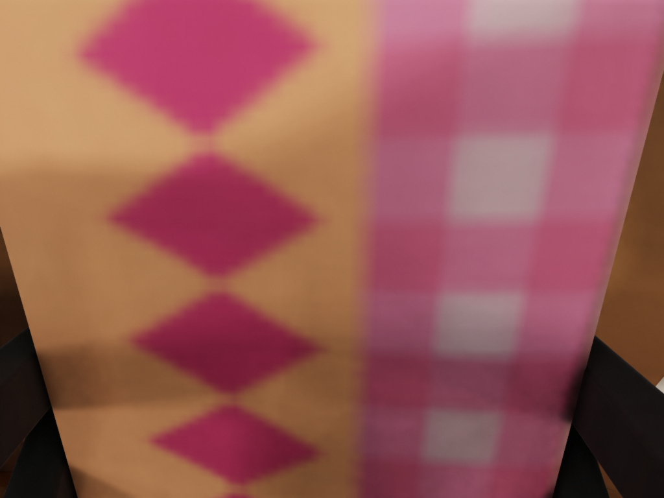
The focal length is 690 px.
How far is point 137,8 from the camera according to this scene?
66 millimetres

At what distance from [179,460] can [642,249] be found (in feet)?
1.35

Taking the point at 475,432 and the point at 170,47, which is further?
the point at 475,432

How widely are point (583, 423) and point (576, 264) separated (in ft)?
0.08

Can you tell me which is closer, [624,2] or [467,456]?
[624,2]

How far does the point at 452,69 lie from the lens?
6.7cm

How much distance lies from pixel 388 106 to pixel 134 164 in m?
0.03

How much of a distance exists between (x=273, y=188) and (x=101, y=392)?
40mm

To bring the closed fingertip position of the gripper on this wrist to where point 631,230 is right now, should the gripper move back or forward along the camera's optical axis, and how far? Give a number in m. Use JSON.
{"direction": "forward", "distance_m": 0.323}

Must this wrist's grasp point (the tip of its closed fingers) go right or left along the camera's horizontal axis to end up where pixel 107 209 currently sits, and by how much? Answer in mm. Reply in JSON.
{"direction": "left", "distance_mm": 22}

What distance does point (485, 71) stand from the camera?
6.7cm

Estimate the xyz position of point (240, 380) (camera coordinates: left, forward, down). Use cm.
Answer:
(1.2, 9.0, 1.7)

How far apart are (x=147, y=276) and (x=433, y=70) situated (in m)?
0.04

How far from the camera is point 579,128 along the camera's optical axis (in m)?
0.07

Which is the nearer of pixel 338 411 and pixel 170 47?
pixel 170 47

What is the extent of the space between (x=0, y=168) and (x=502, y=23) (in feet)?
0.18

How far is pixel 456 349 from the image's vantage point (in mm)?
85

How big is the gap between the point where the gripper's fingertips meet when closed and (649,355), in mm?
444

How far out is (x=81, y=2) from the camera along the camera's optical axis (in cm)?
6.6

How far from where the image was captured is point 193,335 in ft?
0.28

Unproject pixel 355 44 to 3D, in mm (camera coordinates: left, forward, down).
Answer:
(-2, 67, -20)

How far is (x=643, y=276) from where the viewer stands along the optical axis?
0.46m

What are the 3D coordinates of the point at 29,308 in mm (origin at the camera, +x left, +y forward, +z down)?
(38, 86, 7)

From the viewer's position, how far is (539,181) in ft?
0.24

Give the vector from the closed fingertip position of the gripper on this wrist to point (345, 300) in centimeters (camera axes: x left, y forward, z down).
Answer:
(-0.5, -3.2, -0.6)
